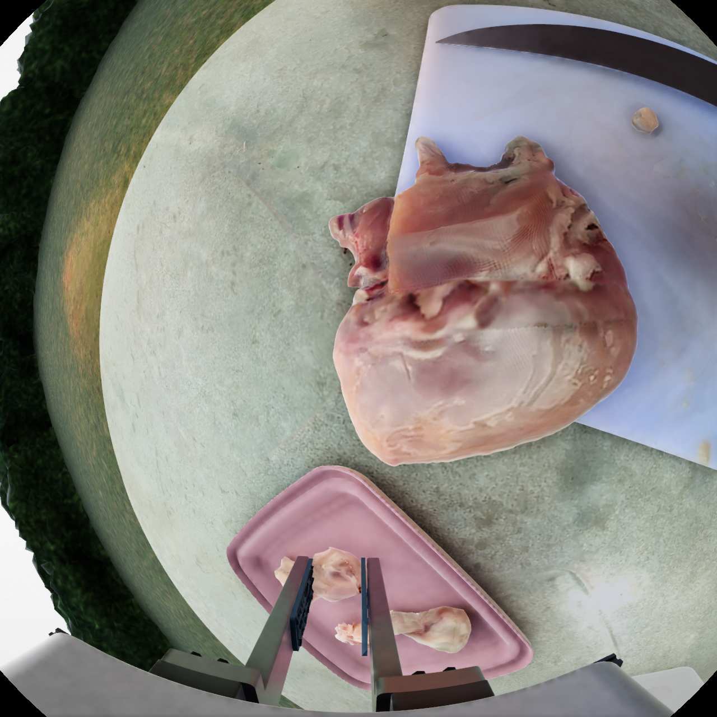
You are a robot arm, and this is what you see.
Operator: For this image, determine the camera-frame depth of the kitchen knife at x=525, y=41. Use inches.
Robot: In camera coordinates, the kitchen knife at x=525, y=41 has a depth of 3.1 in.
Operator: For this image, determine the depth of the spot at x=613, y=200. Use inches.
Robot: In camera coordinates, the spot at x=613, y=200 has a depth of 3.3 in.
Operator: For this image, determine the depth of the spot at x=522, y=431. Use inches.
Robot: In camera coordinates, the spot at x=522, y=431 has a depth of 3.2 in.
